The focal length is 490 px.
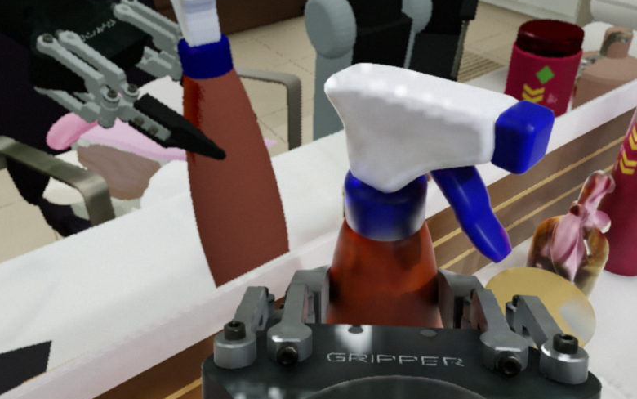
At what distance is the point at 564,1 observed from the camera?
329 millimetres

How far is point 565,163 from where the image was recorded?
461 millimetres

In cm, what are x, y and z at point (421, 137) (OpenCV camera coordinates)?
(3.0, -1.8, 14.2)

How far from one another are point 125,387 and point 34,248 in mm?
110

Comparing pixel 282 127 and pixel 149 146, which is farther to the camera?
pixel 282 127

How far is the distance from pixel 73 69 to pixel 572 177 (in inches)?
18.09

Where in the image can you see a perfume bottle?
[568, 253]

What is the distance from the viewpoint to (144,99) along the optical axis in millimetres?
205

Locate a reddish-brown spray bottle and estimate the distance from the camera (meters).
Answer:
[384,219], 0.172 meters

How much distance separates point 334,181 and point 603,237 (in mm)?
247

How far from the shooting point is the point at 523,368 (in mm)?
115

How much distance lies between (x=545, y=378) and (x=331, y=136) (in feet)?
0.602

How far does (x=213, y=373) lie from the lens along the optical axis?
4.56 inches

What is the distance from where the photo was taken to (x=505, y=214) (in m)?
0.445

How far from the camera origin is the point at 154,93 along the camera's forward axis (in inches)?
8.10

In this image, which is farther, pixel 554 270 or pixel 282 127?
pixel 554 270

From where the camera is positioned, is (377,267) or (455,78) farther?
(455,78)

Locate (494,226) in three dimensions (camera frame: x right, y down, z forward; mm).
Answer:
(55, 8, 153)

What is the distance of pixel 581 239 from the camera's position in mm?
380
